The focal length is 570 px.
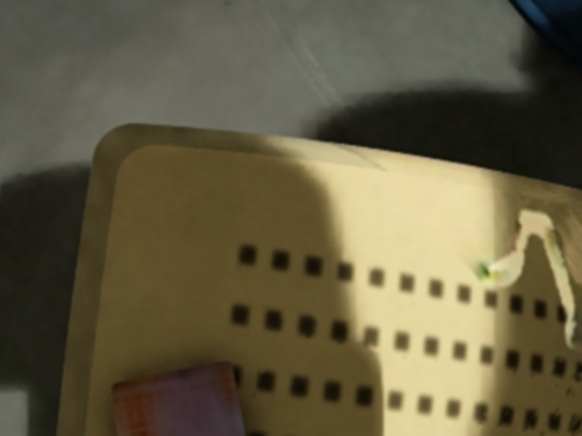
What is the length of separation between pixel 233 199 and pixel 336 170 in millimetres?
37

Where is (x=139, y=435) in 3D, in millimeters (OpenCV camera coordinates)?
(-44, 64, 155)

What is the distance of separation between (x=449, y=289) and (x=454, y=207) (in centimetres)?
2.9

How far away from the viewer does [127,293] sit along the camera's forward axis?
0.17 m

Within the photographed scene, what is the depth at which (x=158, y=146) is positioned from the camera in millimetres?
187

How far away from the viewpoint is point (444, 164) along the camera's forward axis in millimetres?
205

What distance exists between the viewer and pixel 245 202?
18.6cm

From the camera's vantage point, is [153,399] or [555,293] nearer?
[153,399]

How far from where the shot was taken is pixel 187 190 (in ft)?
0.60

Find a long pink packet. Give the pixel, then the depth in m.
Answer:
(184, 430), 0.156 m

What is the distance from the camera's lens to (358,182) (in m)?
0.19

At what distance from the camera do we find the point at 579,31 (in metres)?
0.46

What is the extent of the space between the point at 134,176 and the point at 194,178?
0.066 feet

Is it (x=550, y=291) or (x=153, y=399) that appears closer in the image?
(x=153, y=399)

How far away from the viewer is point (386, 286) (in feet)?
0.61

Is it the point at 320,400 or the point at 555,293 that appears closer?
the point at 320,400

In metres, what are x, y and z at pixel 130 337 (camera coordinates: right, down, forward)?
(-0.050, 0.037, 0.169)

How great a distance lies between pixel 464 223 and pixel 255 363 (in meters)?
0.09
